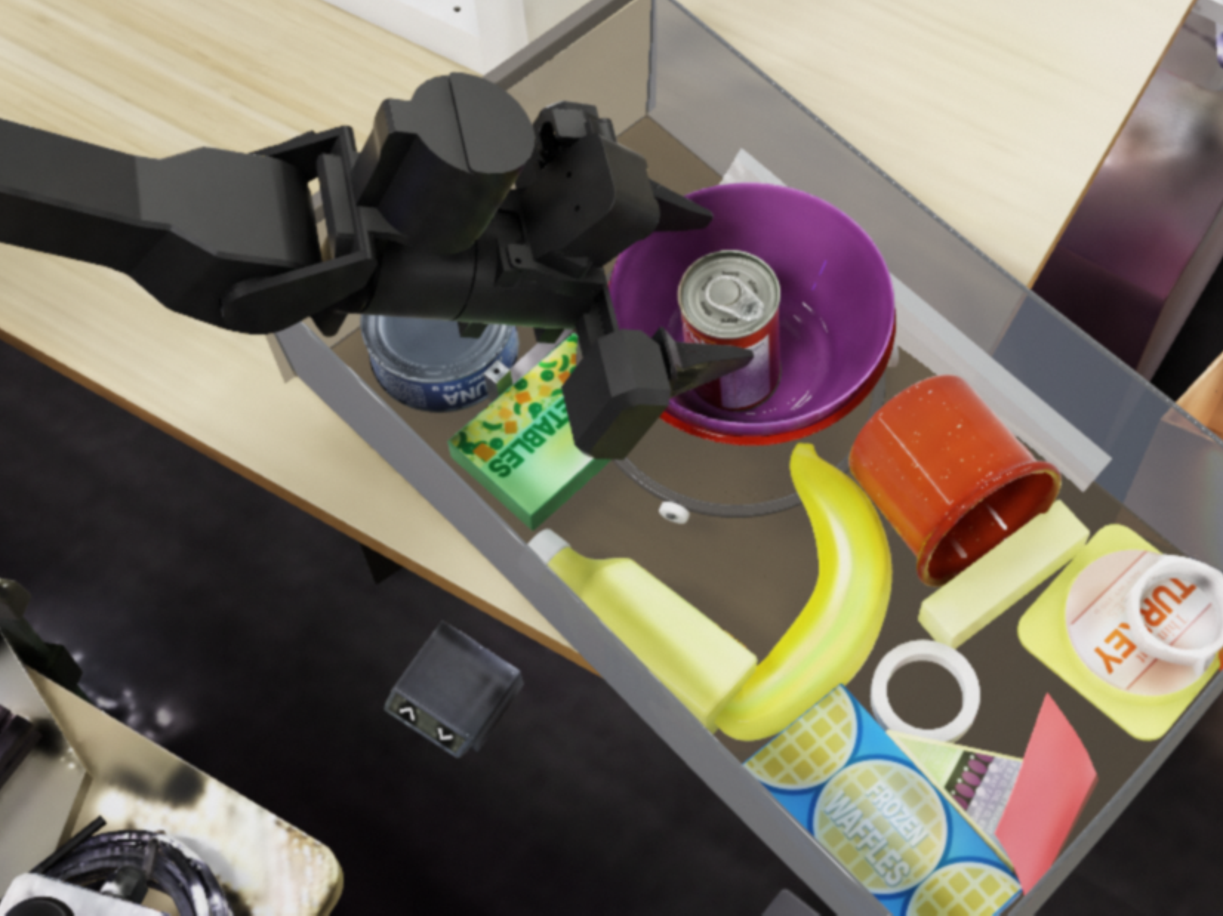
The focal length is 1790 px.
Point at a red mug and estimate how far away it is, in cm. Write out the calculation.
Pixel: (929, 481)
Opposite edges: (884, 516), (1008, 427)
Size in the image = √((1008 - 884)² + (516 - 427)²) = 153 px
True size ≈ 8.0 cm
Depth = focal length × true size / size in the image = 1790 × 8.0 / 153 = 93.6 cm
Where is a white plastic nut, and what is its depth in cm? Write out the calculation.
Pixel: (1211, 583)
Opposite edges: (1148, 653), (1216, 569)
Size in the image = √((1216 - 1148)² + (653 - 569)²) = 108 px
True size ≈ 5.8 cm
Depth = focal length × true size / size in the image = 1790 × 5.8 / 108 = 96.1 cm
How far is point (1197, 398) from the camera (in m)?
1.53
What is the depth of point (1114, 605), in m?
0.95
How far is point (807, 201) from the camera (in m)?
1.02
